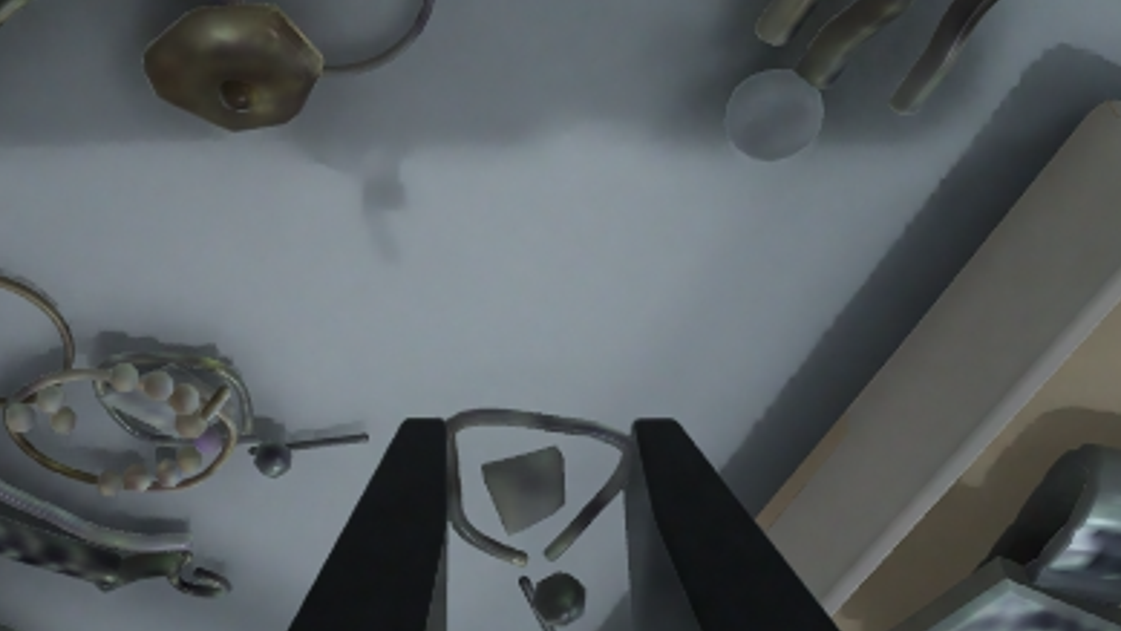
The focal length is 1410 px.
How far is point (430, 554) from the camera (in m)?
0.113
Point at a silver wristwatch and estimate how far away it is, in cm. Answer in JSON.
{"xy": [1067, 620], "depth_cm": 18.5}
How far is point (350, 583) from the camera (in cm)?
11.0
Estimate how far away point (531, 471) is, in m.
0.133
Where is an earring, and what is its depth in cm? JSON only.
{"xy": [563, 424], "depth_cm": 12.8}
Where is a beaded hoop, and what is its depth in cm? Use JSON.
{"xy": [108, 485], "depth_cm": 19.1}
